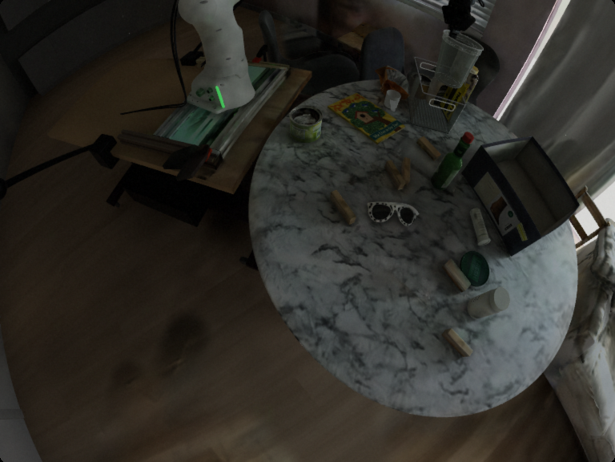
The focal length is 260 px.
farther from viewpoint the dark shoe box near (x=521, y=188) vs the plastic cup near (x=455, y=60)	dark shoe box
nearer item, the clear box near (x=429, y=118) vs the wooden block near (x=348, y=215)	wooden block
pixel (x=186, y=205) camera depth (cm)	113.6
